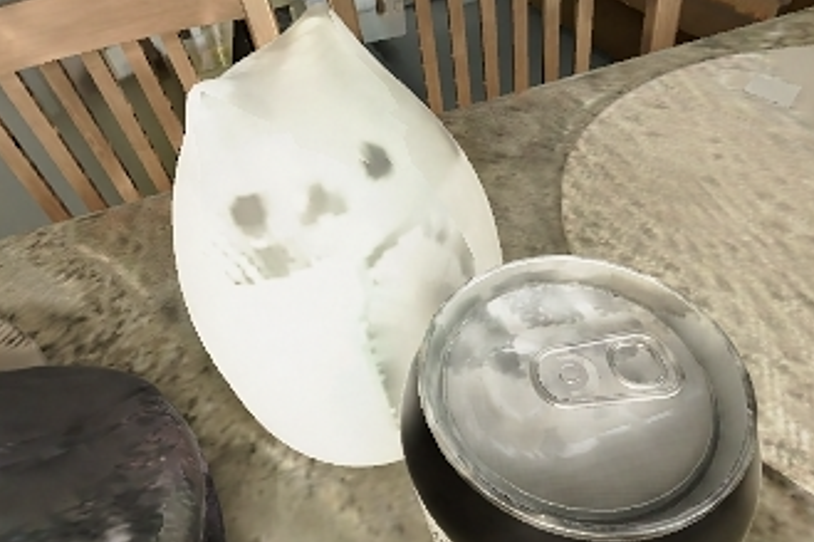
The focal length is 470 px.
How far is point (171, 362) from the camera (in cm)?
25.3
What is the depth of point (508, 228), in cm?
28.2
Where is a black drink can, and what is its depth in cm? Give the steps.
Position in the image: (617, 476)
Opposite edges: (420, 506), (751, 379)
Apparent size = sqrt((751 - 420)^2 + (506 - 379)^2) = 355 px
True size: about 6.0 cm
Depth = focal length * true size / apparent size = 470 * 6.0 / 355 = 7.9 cm
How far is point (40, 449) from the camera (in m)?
0.19
